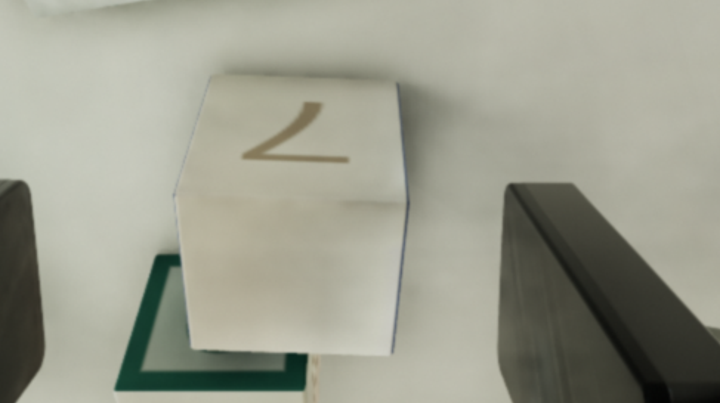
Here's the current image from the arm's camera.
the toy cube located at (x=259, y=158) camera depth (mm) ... 102
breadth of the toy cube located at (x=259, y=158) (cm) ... 3.0
